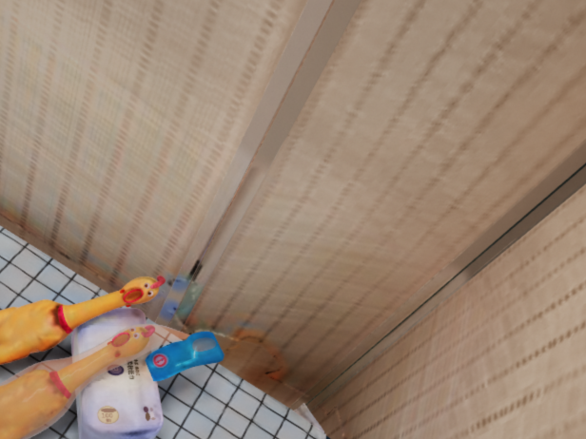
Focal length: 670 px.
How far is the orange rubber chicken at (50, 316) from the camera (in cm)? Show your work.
Real size ~ 6.7 cm
Edges: (45, 299), (59, 342)
Size in the image = sqrt((59 - 45)**2 + (342 - 299)**2) = 45 px
Depth = focal length * real size / size in the image = 670 * 6.7 / 45 = 99.8 cm
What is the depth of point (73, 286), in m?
1.098
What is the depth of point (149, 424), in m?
0.934
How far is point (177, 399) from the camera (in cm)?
105.6
